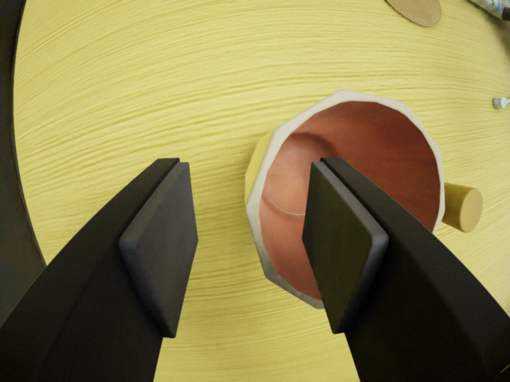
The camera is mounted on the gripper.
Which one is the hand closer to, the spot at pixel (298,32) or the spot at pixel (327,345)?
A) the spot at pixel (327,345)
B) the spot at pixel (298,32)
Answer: B) the spot at pixel (298,32)
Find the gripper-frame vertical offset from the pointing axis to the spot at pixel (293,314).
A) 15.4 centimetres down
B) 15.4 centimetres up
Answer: A) 15.4 centimetres down
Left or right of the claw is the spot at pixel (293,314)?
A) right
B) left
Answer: A) right
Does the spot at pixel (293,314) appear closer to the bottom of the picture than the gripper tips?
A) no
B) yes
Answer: B) yes
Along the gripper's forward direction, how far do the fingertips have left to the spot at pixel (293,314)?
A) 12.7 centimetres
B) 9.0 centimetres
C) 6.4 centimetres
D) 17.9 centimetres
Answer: C) 6.4 centimetres
